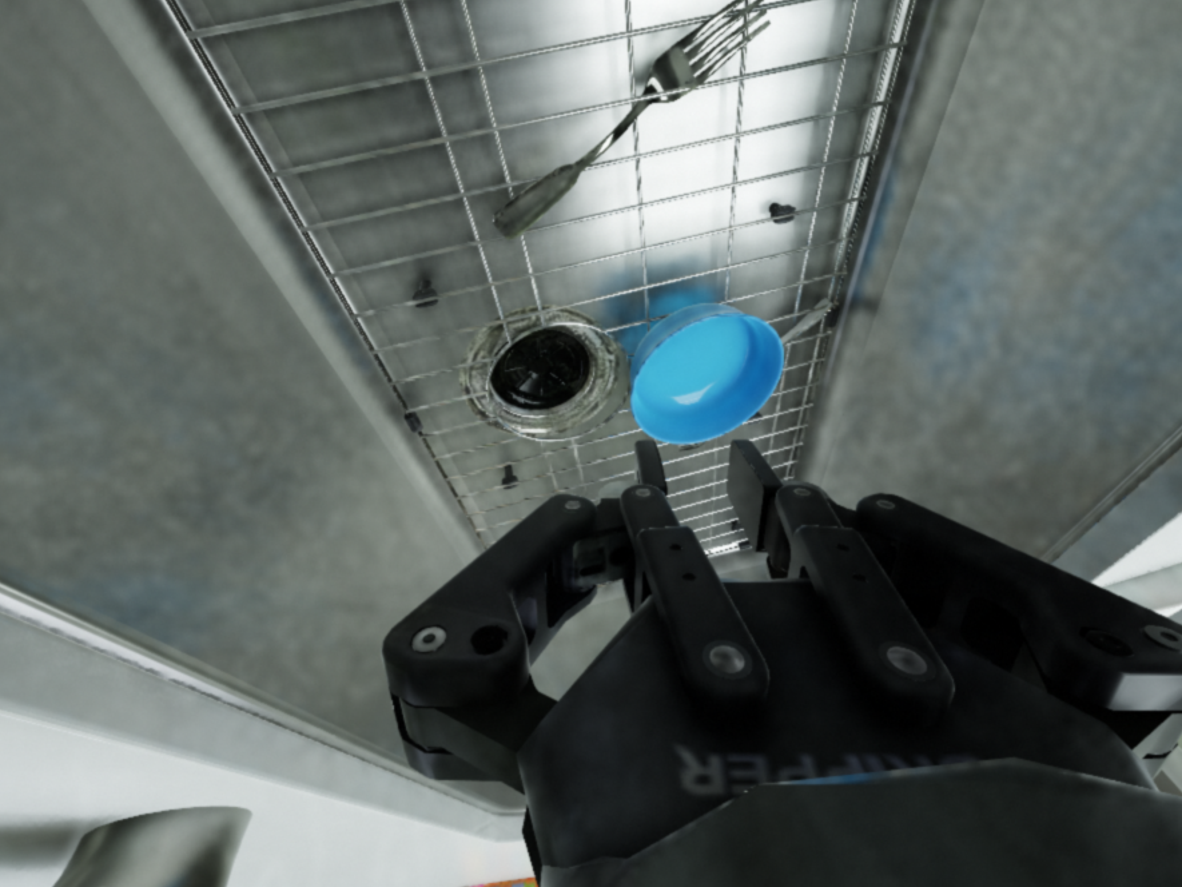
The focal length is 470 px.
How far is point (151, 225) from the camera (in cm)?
18.3
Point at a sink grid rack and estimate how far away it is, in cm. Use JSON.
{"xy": [780, 211], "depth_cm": 31.0}
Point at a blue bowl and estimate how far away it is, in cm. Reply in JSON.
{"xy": [696, 390], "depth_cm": 39.6}
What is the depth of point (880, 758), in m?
0.060
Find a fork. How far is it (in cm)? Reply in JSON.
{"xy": [660, 78], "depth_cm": 24.6}
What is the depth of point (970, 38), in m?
0.247
